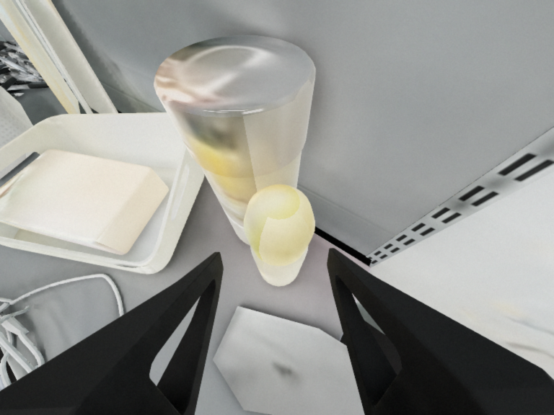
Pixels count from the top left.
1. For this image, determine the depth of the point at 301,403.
approximately 15.9 cm
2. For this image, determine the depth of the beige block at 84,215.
approximately 20.6 cm
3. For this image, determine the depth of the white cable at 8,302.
approximately 19.8 cm
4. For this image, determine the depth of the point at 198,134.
approximately 8.9 cm
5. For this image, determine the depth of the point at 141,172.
approximately 23.8 cm
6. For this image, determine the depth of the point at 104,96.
approximately 31.3 cm
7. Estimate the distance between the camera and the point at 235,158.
approximately 9.8 cm
